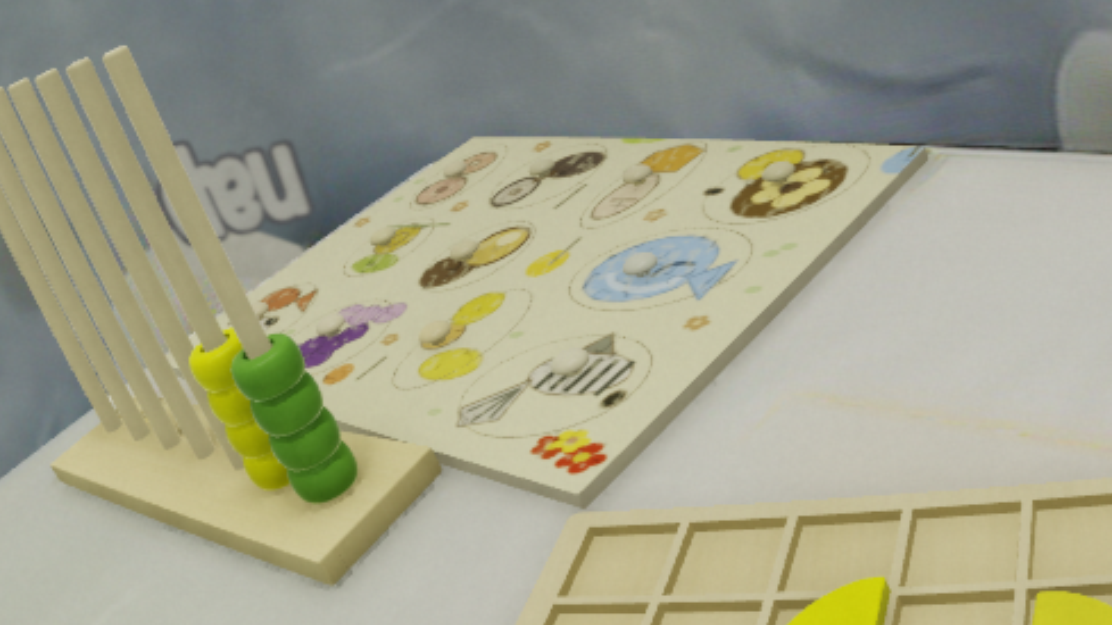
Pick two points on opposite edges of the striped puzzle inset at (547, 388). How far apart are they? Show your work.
Physical size ≈ 6.7 cm
Endpoints: (460, 418), (650, 355)
Apparent size = √((650 − 460)² + (418 − 355)²) = 200 px
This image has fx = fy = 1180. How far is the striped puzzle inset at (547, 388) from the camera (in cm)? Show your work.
Depth = focal length × physical size / apparent size = 1180 × 6.7 / 200 = 39.5 cm
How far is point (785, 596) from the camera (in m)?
0.268
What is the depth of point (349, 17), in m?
0.640
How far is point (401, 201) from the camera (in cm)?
61.1
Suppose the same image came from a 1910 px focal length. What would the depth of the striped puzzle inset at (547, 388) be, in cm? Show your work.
Depth = focal length × physical size / apparent size = 1910 × 6.7 / 200 = 64.0 cm
